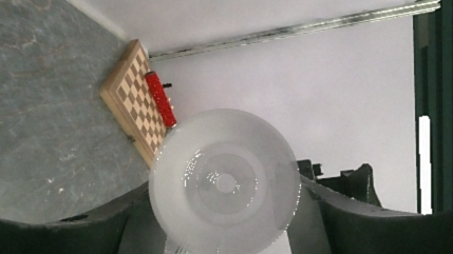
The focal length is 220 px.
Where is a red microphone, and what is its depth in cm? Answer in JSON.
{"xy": [153, 83], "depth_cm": 68.3}
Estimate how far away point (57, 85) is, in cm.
38.6
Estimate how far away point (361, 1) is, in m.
0.70
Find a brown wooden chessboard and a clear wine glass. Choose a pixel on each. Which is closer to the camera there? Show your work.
Brown wooden chessboard: at (133, 91), depth ~ 60.2 cm
Clear wine glass: at (216, 154), depth ~ 17.2 cm
Depths: 17.2 < 60.2
Closer: clear wine glass
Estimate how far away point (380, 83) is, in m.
0.82
